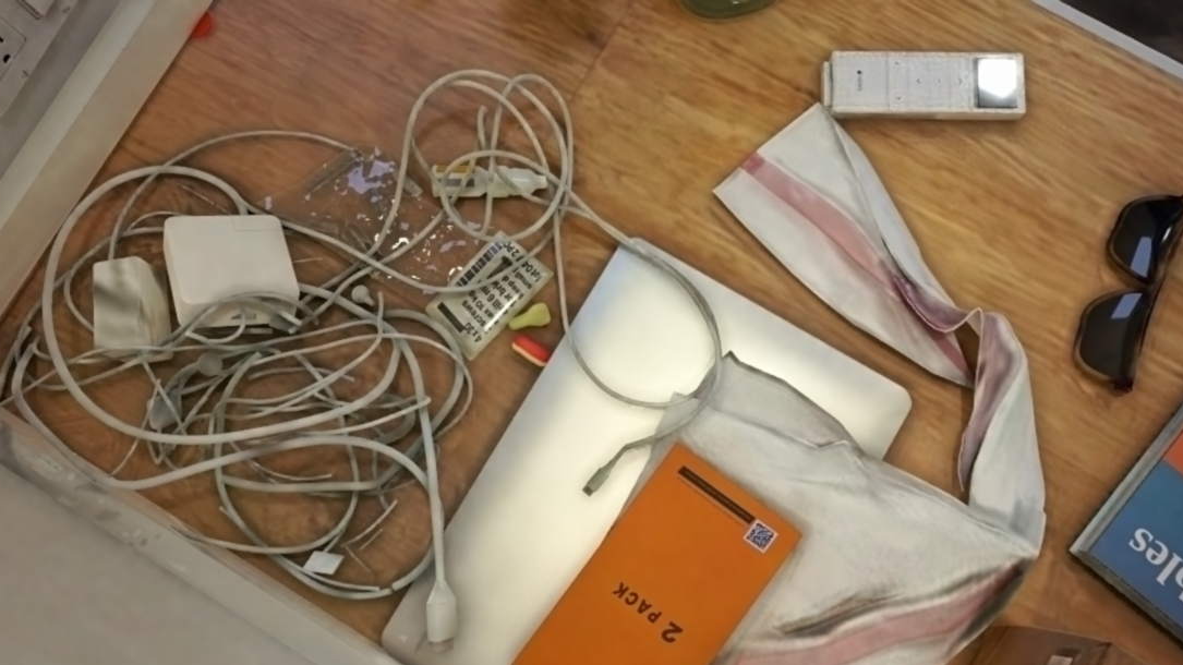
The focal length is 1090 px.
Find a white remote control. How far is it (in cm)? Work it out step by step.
Position in the image: (897, 92)
Edges: (821, 84), (1024, 86)
Span in pixels = sqrt((1024 - 821)^2 + (86 - 84)^2) = 203 px
Physical span ≈ 13.6 cm
Distance from the camera = focal length * physical span / span in pixels = 1090 * 13.6 / 203 = 73.0 cm
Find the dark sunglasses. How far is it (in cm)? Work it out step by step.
Position in the image: (1150, 231)
Edges: (1098, 379), (1158, 195)
Span in pixels = sqrt((1158 - 1098)^2 + (379 - 195)^2) = 194 px
Physical span ≈ 13.2 cm
Distance from the camera = focal length * physical span / span in pixels = 1090 * 13.2 / 194 = 74.2 cm
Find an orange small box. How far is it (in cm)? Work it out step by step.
Position in the image: (673, 549)
Edges: (592, 555), (719, 649)
Span in pixels = sqrt((719 - 592)^2 + (649 - 555)^2) = 158 px
Physical span ≈ 9.5 cm
Distance from the camera = focal length * physical span / span in pixels = 1090 * 9.5 / 158 = 65.5 cm
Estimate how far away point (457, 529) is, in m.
0.690
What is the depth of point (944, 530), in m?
0.658
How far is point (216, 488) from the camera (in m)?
0.711
